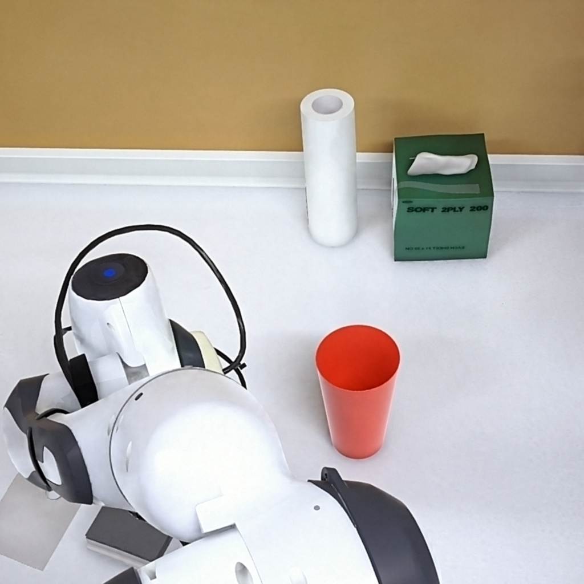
The green tissue box near <428, 202> closer than 1 metre to the lens? -> No
Work out how far the point at <307, 72> is from the camera's viewpoint. [m] -> About 1.61 metres
Depth to the point at <514, 503>, please. [m] -> About 1.41 metres
